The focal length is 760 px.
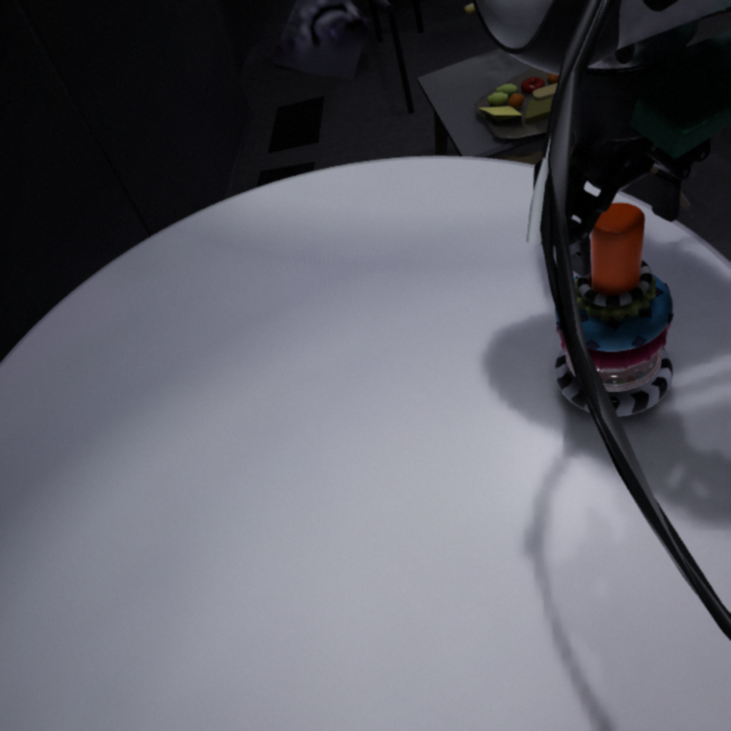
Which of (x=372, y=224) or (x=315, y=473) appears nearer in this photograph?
(x=315, y=473)

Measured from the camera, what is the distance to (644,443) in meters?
0.674

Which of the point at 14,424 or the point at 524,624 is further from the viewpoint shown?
the point at 14,424

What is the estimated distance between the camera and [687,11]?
0.345 meters

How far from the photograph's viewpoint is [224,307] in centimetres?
93.2

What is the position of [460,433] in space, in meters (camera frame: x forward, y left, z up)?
(0.726, -0.092, -0.065)

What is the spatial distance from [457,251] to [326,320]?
17.9 cm

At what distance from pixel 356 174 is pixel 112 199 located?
4.543 ft

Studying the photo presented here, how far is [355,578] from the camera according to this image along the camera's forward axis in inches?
25.53

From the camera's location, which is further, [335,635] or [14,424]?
[14,424]

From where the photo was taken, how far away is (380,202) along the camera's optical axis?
100.7 centimetres

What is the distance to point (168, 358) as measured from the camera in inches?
35.16

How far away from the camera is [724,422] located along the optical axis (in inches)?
26.39

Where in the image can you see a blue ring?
(624, 336)

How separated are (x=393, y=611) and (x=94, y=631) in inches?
10.66

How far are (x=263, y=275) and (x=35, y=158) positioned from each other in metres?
1.221

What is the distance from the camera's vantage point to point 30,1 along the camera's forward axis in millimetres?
1930

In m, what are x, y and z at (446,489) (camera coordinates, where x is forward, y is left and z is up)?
(0.688, -0.073, -0.113)
